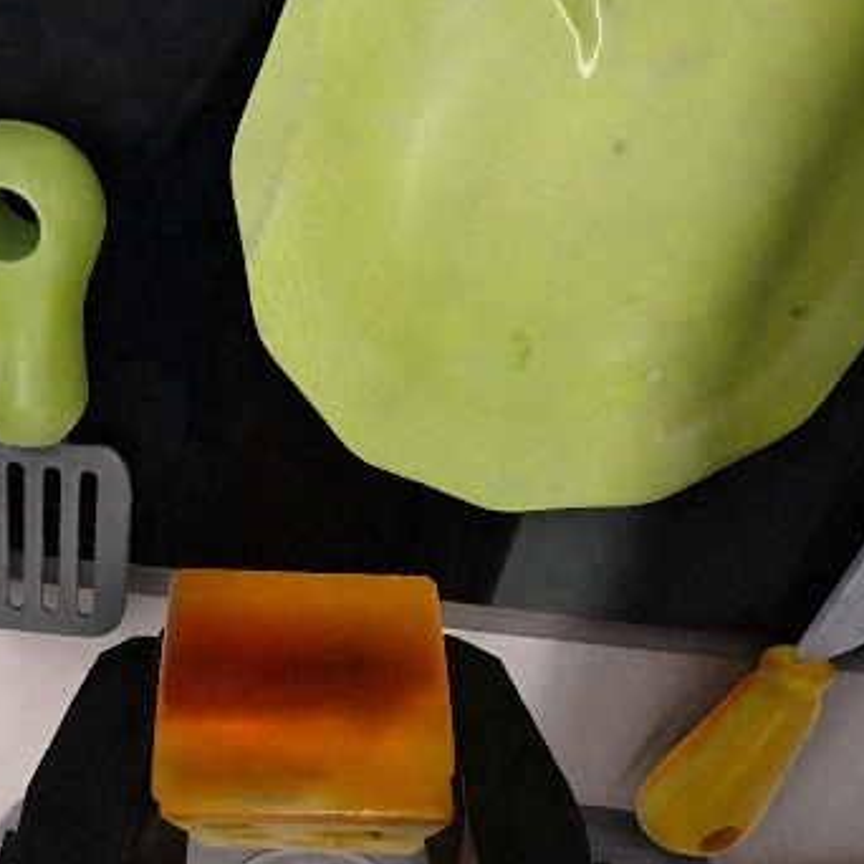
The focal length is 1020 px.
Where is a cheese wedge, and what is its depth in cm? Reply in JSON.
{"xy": [289, 711], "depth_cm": 12.4}
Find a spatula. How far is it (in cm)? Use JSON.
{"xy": [3, 339], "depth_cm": 14.5}
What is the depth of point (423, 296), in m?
0.157
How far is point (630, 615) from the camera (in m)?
0.199
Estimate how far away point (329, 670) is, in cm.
12.8
